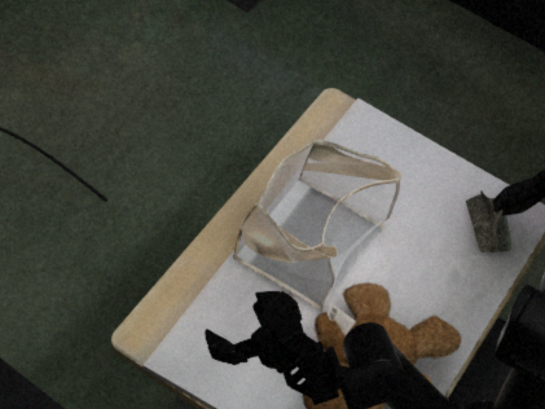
Please report the distance between the lens and the grey textured cloth at (488, 237). That's 2.41 meters.
At what distance from the camera does the clear tote bag at (313, 250) appear? I'd say 2.13 meters.
From where the camera sits, does the surface at (102, 197) lie nearer than the surface at (421, 232)? No
